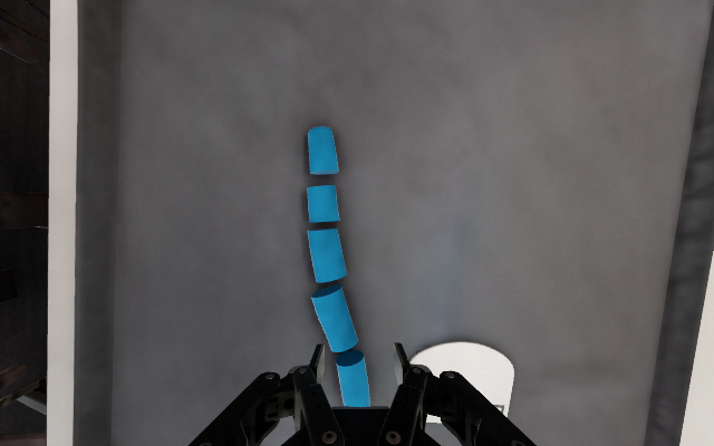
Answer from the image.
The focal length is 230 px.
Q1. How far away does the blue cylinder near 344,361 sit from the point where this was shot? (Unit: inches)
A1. 9.1

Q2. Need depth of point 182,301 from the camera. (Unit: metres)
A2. 0.233

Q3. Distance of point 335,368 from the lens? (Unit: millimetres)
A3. 247

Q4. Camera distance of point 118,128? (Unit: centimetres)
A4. 21.9

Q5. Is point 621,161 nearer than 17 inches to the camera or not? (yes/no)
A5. Yes.

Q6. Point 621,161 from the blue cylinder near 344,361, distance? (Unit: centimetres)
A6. 36.4

